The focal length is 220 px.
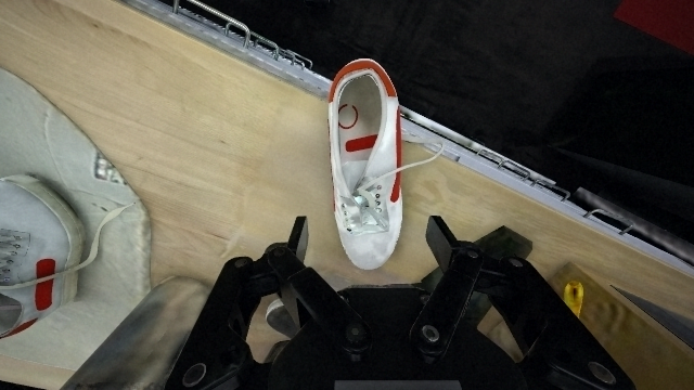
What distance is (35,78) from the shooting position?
23.4cm

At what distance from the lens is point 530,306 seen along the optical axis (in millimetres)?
95

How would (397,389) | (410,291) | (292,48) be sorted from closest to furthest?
1. (397,389)
2. (410,291)
3. (292,48)

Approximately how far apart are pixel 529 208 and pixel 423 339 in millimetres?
306

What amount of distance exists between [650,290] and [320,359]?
1.859 ft

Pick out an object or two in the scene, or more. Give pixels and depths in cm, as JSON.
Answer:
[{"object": "white red sneaker", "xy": [356, 87], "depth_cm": 22.1}]

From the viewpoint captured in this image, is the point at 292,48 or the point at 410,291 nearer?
the point at 410,291

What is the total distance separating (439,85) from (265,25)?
77.8 cm

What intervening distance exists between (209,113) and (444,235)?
26.3cm

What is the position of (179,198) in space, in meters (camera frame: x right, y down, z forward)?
(-0.218, 0.005, 0.293)

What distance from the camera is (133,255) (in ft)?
1.084

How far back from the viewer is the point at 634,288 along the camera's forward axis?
34.4 cm

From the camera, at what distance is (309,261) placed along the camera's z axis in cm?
33.5

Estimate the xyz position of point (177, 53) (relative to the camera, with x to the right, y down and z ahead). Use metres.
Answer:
(-0.168, -0.140, 0.223)

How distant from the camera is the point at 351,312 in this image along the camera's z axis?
0.082 meters

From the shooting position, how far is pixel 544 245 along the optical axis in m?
0.317

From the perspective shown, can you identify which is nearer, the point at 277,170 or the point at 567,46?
the point at 277,170

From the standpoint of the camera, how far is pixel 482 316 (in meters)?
0.317
